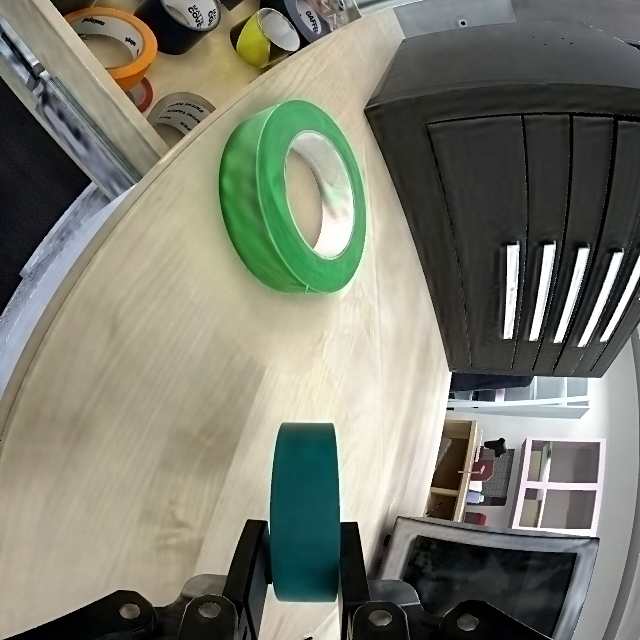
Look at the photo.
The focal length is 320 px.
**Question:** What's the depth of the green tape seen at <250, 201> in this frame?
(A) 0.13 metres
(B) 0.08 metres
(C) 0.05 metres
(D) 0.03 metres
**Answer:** (A)

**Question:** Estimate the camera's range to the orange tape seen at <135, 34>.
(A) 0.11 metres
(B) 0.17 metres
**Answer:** (B)

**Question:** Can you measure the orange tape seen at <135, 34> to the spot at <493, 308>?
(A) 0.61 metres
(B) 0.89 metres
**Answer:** (A)

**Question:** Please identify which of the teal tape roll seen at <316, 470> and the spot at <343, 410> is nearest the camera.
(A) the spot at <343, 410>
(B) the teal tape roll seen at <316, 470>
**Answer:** (B)

